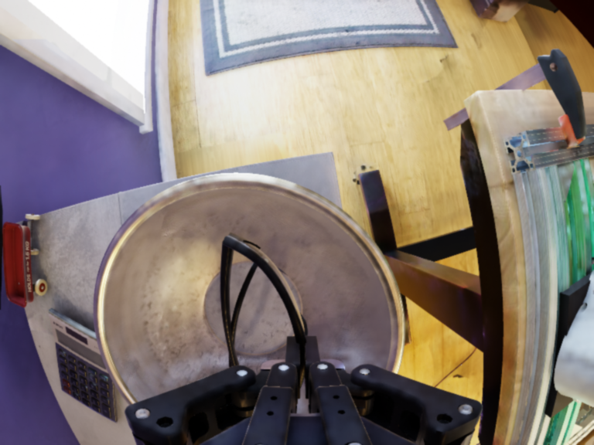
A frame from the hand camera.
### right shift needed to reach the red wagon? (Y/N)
N

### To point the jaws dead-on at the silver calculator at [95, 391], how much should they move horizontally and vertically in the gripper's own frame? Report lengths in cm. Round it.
left: 25 cm / down: 13 cm

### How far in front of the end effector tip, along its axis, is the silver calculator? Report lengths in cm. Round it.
approximately 9 cm

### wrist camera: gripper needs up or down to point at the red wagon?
up

